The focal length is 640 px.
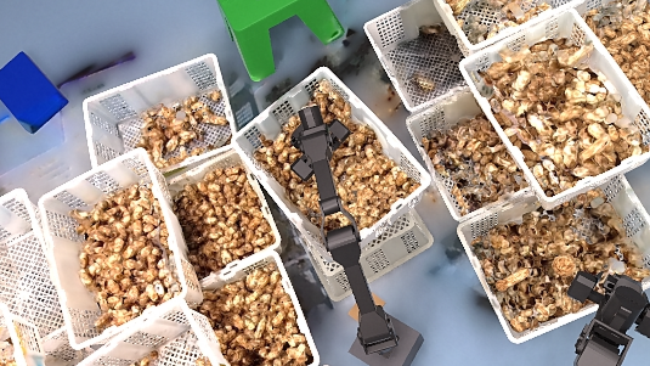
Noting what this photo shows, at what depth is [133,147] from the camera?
2267 mm

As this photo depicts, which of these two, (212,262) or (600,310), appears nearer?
(600,310)

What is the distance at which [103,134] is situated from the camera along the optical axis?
7.177 feet

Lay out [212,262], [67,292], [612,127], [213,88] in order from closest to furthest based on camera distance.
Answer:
[612,127] < [67,292] < [212,262] < [213,88]

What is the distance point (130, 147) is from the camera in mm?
2265

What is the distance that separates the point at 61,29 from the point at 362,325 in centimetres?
173.5

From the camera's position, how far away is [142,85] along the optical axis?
7.092 feet

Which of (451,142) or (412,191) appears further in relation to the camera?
(451,142)

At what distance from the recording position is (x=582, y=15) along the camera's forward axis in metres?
1.96

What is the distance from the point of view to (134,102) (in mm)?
2225

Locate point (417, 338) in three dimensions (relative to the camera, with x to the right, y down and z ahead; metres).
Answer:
(0.242, 0.408, 1.681)

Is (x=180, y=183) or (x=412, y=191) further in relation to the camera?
(x=180, y=183)

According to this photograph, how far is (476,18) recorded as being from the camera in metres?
1.93

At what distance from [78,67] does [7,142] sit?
0.37 m

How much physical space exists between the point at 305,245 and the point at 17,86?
1260 mm

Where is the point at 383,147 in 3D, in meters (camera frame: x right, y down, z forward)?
(0.166, -0.100, 1.825)

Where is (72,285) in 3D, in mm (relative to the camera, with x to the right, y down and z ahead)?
(-713, 288, 1841)

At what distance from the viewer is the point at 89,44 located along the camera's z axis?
96.70 inches

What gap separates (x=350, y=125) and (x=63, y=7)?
1.41 metres

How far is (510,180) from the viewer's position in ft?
6.19

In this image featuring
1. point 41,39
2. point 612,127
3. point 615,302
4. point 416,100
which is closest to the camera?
point 615,302

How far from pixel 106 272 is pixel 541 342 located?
1.25 metres

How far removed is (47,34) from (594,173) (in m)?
2.04
